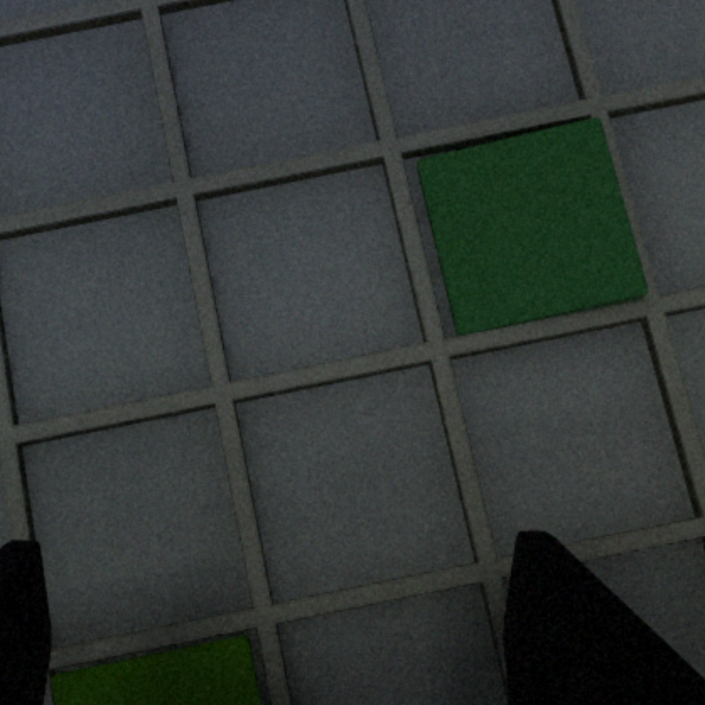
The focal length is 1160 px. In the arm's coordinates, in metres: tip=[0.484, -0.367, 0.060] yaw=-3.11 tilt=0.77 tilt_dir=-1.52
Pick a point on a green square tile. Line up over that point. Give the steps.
Green square tile: pixel (543, 198)
Going straight down, the gripper lands at: (286, 586)
Offset right in the picture ≈ 0.035 m
Offset up in the picture ≈ 0.053 m
Picture right, in the arm's axes = (cos(yaw), sin(yaw)) = (cos(-3.11), sin(-3.11)) = (-1.000, -0.032)
Picture up, in the arm's axes = (-sin(yaw), cos(yaw)) = (0.032, -1.000)
Move = offset right * picture right + offset up * picture up = 0.035 * (-1.000, -0.032) + 0.053 * (0.032, -1.000) = (-0.033, -0.054) m
Goal = tip + move = (0.484, -0.367) + (-0.033, -0.054) = (0.451, -0.421) m
Distance to move = sqrt((-0.033)^2 + (-0.054)^2) = 0.063 m
Lined up to begin with (within 0.02 m)? 0.063 >= 0.02, so no
